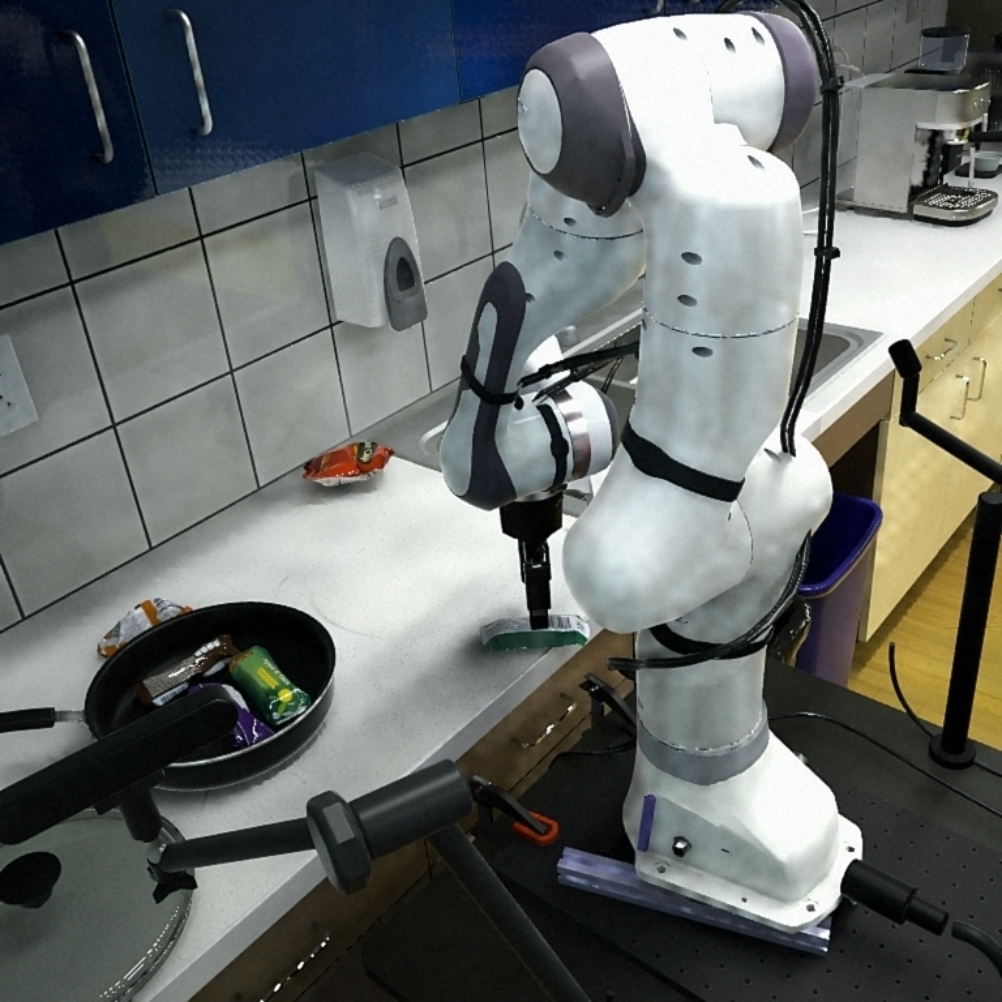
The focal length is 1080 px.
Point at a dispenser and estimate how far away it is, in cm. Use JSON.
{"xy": [398, 261], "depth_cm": 165.2}
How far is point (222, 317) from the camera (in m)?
1.557
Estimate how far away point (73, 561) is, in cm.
147.5
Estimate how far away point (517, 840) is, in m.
1.097
